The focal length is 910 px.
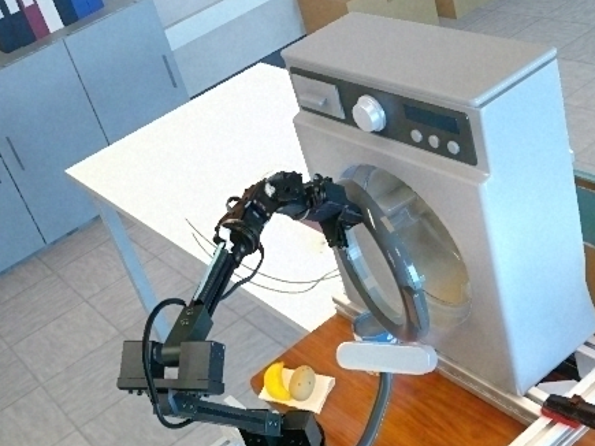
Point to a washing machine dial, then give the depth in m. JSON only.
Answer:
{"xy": [361, 112], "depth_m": 1.166}

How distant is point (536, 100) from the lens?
1.060 m

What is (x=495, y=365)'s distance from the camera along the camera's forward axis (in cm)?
123.6

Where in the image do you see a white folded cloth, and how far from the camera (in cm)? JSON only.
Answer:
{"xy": [323, 382], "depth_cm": 140.9}

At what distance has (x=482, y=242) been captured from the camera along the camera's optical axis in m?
1.108

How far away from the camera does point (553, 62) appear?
1.057m

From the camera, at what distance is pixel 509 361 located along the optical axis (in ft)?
3.944

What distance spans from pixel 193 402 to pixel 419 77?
1.563 ft

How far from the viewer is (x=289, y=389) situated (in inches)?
54.57

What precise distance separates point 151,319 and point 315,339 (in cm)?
68.9

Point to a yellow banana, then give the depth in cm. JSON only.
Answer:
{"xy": [272, 387], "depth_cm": 140.4}

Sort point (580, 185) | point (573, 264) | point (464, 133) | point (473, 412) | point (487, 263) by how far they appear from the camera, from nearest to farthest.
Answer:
1. point (464, 133)
2. point (487, 263)
3. point (573, 264)
4. point (473, 412)
5. point (580, 185)

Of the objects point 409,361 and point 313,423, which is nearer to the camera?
point 409,361

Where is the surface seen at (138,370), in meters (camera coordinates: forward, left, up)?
(0.888, 0.156, -0.144)

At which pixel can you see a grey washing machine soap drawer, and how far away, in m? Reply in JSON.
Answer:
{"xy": [308, 97], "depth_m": 1.264}

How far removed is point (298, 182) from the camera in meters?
1.092

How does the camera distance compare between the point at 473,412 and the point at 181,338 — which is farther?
the point at 473,412

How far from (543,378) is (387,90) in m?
0.486

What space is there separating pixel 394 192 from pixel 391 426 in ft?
1.150

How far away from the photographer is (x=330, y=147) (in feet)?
4.228

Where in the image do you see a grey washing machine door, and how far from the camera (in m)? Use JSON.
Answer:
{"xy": [383, 282], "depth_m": 1.289}

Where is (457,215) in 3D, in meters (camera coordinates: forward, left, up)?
(1.120, -0.197, 0.009)

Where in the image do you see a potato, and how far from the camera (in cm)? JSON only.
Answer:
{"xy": [300, 391], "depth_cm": 137.4}
